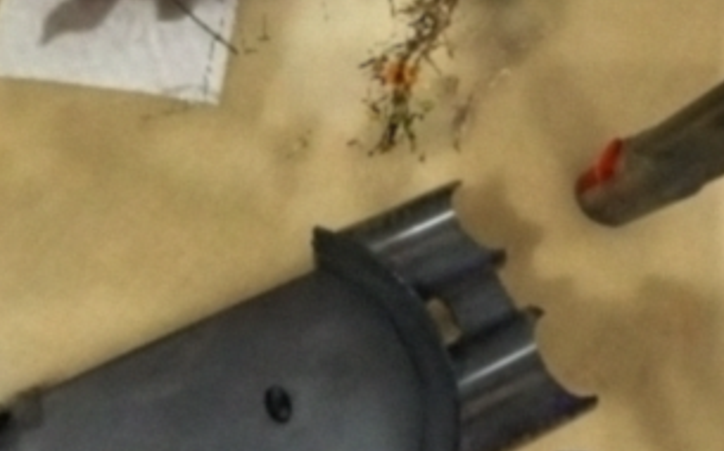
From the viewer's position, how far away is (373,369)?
0.888 feet

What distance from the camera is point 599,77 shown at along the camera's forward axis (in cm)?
33.6

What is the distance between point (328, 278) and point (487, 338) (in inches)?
3.34

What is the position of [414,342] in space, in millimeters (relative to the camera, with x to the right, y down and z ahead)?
(20, 50, 260)

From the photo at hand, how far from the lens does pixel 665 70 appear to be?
34.3 cm

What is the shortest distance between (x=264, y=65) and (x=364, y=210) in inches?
4.02

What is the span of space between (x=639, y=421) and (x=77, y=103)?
1.068 feet

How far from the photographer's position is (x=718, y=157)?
9.36 inches

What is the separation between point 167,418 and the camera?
254 millimetres

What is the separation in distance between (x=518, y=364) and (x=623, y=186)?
0.11m

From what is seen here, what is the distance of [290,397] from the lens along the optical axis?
0.26 m

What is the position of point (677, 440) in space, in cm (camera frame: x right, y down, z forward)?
(13.9, 9.5, 29.3)

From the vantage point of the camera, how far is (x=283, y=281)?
0.29m

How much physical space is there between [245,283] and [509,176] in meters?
0.15

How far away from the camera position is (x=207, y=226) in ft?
0.94

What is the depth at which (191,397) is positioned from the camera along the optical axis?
0.26 metres

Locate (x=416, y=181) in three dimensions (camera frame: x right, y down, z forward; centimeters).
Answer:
(2.6, -2.5, 30.7)
